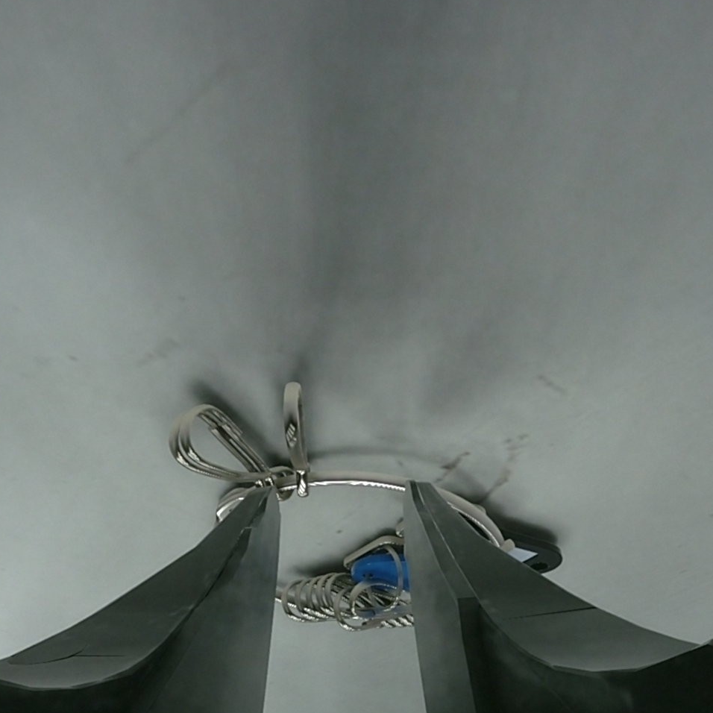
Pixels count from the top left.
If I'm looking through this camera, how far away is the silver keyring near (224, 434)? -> Around 15 cm.
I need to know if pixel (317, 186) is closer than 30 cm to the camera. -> Yes.
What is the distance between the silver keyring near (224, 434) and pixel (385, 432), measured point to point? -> Around 4 cm.
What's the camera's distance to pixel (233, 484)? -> Around 17 cm.
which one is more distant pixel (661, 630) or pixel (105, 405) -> Pixel (661, 630).
